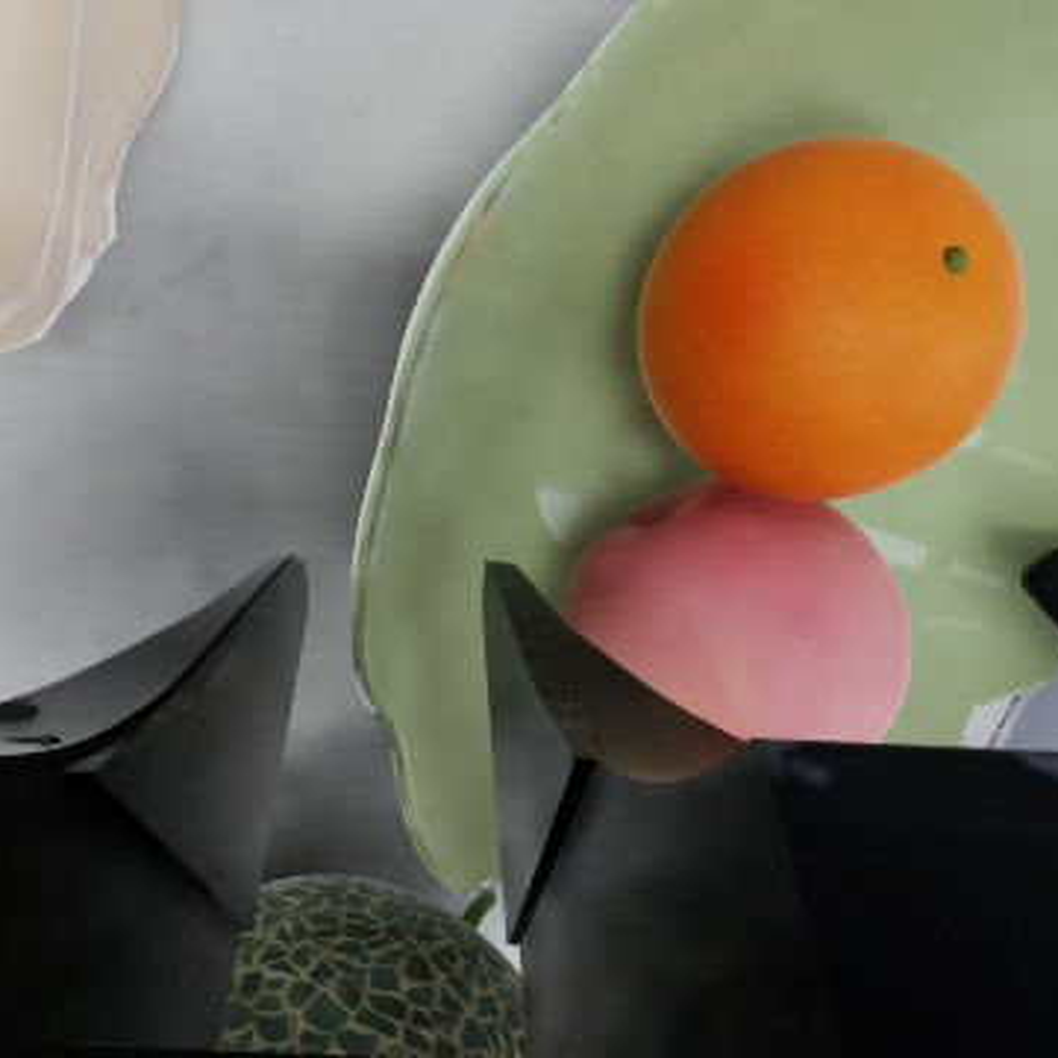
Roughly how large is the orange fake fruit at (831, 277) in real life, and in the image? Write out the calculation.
Actual size ≈ 7.1 cm
Endpoints: (831, 135), (831, 498)
Apparent size = 498 - 135 = 363 px
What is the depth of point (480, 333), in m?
0.174
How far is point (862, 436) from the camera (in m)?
0.155
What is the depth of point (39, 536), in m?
0.171
